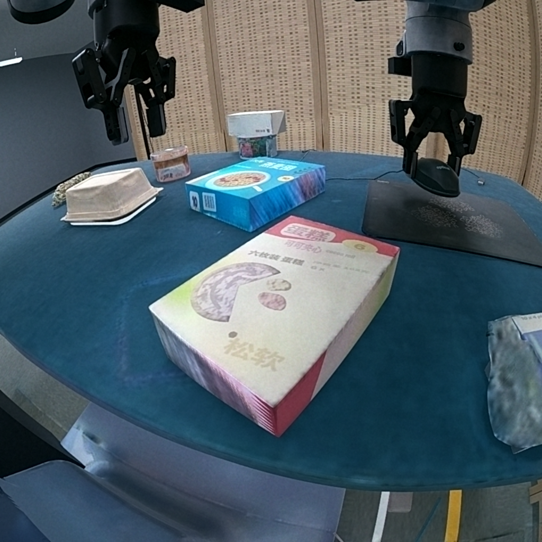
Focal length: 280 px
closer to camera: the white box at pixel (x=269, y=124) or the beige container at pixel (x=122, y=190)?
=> the beige container
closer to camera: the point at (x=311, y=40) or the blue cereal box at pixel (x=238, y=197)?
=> the blue cereal box at pixel (x=238, y=197)
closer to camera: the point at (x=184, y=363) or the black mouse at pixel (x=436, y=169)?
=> the point at (x=184, y=363)
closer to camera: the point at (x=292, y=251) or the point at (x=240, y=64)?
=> the point at (x=292, y=251)
